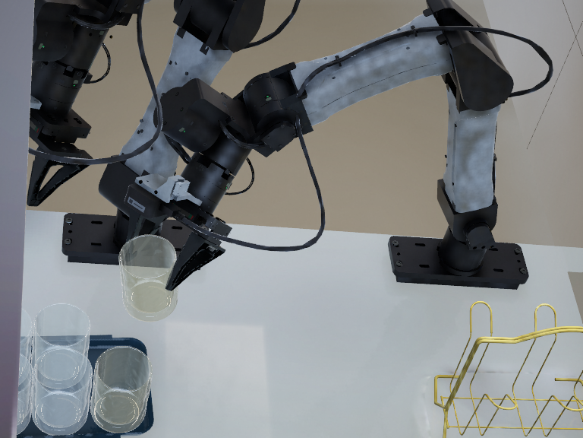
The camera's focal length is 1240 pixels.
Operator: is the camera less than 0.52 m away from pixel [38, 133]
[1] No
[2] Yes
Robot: 1
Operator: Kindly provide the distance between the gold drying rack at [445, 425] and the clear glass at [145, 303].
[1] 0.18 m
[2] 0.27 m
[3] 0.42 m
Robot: 3
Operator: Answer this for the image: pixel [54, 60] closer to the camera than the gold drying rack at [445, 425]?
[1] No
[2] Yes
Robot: 2
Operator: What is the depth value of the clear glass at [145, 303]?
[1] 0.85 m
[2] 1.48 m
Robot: 2
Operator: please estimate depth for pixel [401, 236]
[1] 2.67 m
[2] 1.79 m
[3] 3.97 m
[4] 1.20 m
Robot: 2
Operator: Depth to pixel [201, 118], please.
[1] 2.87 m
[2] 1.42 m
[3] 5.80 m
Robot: 2
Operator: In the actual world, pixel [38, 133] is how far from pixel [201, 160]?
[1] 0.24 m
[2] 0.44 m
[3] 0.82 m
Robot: 1
